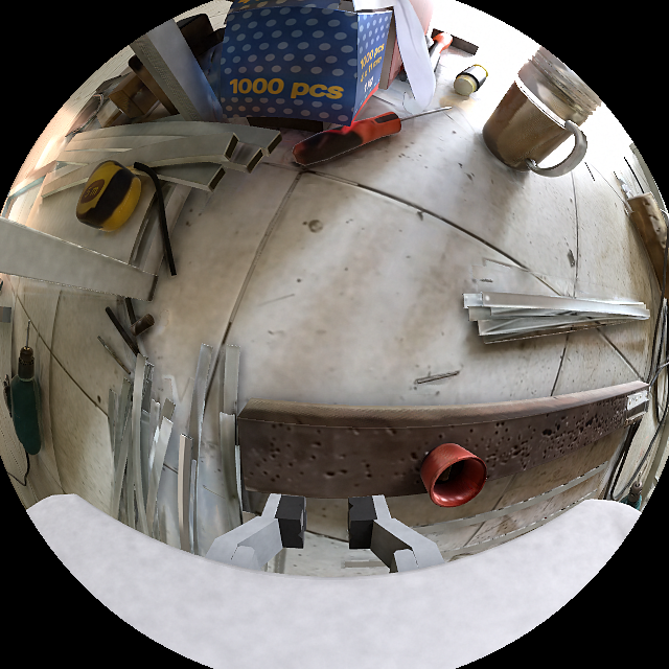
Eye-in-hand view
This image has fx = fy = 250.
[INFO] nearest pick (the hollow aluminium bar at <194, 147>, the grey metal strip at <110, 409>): The hollow aluminium bar.
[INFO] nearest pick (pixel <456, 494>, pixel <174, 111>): Pixel <456, 494>.
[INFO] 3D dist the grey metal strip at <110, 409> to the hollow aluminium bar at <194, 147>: 269 millimetres.
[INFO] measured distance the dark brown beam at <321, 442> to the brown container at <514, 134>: 315 millimetres.
